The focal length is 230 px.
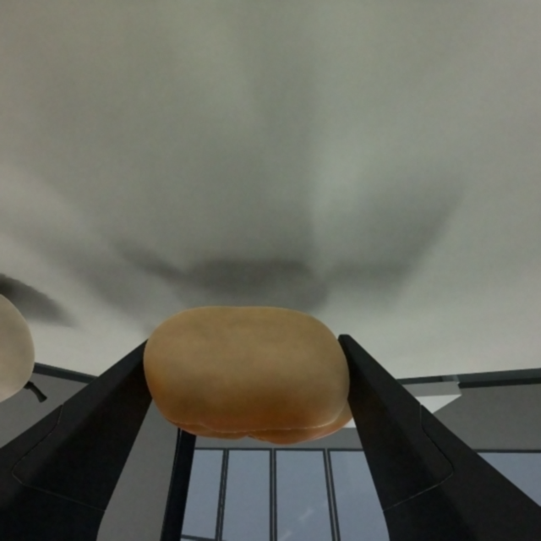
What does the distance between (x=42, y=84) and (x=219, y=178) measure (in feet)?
0.165

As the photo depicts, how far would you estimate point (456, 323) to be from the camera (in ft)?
0.610

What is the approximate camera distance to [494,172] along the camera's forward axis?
82 millimetres

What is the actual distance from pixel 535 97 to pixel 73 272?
20.2 cm

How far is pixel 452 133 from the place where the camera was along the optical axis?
0.072m

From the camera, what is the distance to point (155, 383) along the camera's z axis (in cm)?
7.4

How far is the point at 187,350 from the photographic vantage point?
7.2 centimetres

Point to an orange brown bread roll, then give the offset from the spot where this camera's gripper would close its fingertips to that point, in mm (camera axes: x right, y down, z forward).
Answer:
(249,390), offset (0, 7, -30)

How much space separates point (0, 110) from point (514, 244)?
0.204m

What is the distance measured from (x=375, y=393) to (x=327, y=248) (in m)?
0.066

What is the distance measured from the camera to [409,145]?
75 millimetres

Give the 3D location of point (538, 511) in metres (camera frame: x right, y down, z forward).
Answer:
(0.049, 0.044, 0.042)

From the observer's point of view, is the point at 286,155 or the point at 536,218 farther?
the point at 536,218

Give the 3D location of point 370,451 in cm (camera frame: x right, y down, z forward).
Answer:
(3.2, 5.8, 7.4)

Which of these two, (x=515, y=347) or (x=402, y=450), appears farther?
(x=515, y=347)

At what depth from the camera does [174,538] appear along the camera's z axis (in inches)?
12.53

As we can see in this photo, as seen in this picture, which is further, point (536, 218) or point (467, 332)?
point (467, 332)

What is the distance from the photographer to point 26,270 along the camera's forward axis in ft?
0.420
